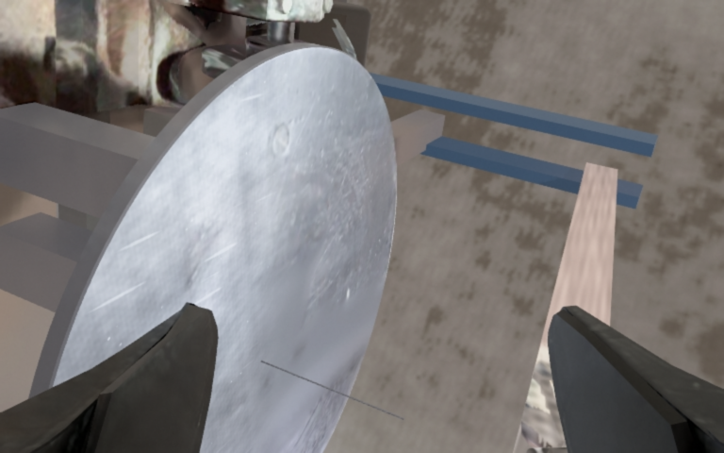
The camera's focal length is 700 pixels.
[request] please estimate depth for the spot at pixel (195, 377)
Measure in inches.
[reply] 5.4
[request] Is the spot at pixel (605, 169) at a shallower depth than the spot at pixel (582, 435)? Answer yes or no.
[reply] No
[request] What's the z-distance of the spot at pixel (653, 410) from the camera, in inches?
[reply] 3.7
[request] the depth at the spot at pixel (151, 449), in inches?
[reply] 4.4
